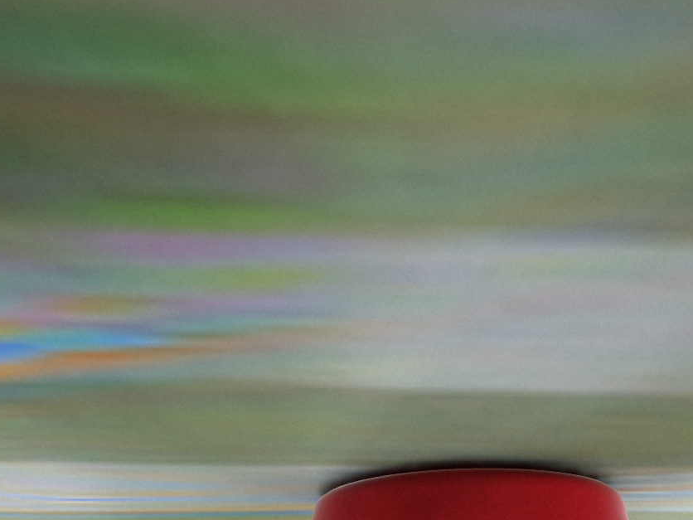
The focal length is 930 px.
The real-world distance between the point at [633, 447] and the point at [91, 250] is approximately 8 centimeters.
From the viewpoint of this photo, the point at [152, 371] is 9 centimeters away.
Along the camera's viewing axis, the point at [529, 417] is 10 centimeters out.
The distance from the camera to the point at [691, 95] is 5 centimeters.
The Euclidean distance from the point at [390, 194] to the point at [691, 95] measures 2 centimeters.
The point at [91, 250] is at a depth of 7 centimeters.
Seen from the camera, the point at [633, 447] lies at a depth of 12 centimeters.
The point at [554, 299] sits 7 centimeters from the camera.
